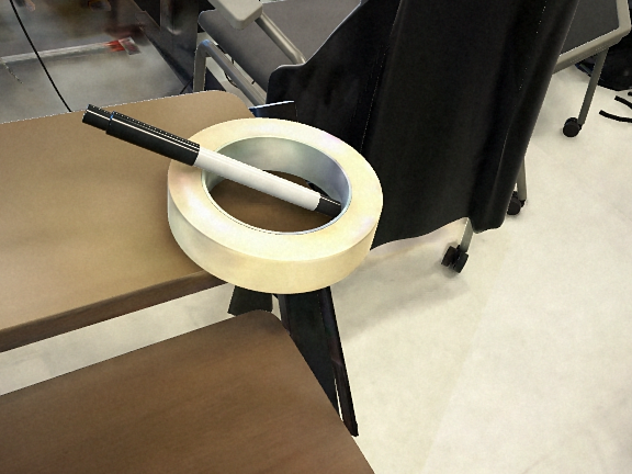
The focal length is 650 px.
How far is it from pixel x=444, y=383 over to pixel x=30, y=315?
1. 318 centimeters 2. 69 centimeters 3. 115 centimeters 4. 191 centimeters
3
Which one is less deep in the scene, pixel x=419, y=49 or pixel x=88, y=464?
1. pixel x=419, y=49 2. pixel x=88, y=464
2
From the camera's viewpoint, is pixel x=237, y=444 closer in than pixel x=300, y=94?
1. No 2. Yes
2
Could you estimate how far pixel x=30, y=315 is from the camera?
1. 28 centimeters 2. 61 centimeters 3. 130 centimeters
1
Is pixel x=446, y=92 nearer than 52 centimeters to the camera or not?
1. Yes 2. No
2
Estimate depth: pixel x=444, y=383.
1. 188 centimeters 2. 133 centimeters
2
